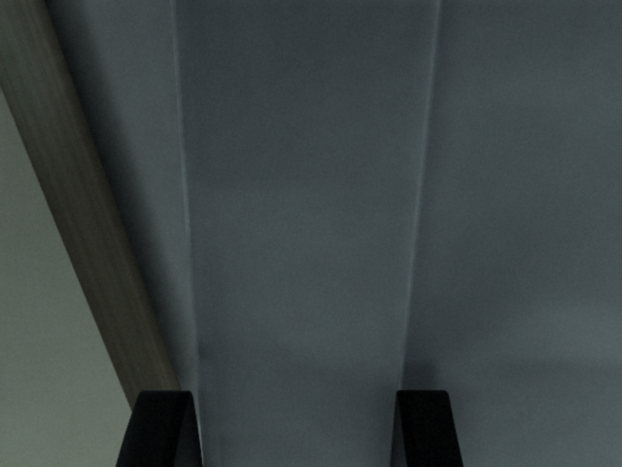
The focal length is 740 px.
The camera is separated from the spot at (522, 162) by 3 in.
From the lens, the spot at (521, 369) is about 4 in away.
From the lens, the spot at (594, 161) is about 3 in away.
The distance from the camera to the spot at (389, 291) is 3 in.
